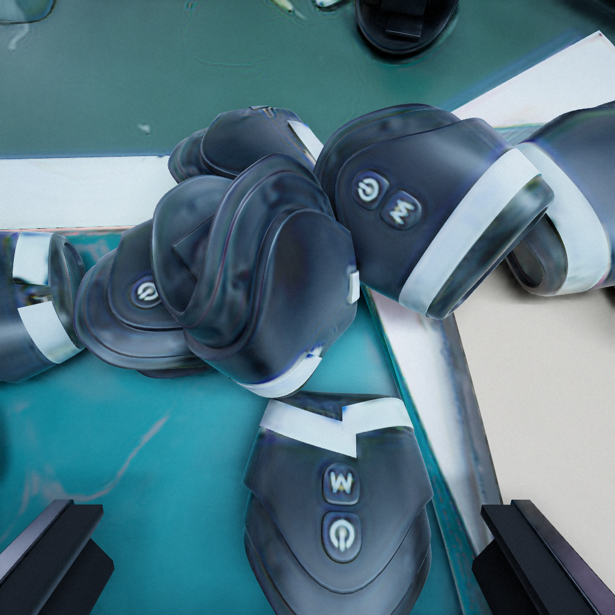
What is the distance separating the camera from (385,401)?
0.327 feet

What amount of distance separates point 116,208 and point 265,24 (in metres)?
0.14

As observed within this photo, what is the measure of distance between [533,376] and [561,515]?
0.04 m

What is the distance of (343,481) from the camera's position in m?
0.08

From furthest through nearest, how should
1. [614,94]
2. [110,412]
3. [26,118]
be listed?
1. [26,118]
2. [614,94]
3. [110,412]

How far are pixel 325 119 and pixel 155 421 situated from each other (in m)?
0.16

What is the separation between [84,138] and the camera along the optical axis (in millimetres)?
167

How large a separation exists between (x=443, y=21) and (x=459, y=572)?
9.82 inches

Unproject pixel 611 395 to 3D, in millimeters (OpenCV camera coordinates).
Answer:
(97, 28, 104)

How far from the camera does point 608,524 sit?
0.09m

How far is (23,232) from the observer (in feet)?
0.38

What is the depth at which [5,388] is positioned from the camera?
125mm

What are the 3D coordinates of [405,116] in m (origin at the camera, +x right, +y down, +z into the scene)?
(0.026, -0.051, 0.087)

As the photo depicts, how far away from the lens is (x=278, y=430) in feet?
0.31

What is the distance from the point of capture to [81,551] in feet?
0.25

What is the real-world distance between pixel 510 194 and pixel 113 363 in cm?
11.1

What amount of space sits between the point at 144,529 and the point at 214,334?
3.37 inches

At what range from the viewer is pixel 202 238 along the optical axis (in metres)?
0.09

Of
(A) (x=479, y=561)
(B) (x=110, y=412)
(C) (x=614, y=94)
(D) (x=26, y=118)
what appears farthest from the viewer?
(D) (x=26, y=118)

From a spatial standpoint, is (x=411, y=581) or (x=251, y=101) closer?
(x=411, y=581)

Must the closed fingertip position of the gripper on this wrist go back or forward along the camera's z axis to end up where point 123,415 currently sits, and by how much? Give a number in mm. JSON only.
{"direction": "forward", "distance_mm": 25}

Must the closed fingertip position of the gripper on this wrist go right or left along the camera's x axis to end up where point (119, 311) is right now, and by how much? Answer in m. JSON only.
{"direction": "left", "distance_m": 0.049}

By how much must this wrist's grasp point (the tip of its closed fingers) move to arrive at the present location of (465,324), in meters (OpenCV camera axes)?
(0.056, -0.047, 0.011)

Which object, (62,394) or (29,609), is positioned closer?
(29,609)

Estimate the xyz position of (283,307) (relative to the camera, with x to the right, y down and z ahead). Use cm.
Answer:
(-0.5, 0.0, 7.3)

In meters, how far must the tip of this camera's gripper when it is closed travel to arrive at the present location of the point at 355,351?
0.05

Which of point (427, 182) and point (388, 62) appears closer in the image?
point (427, 182)
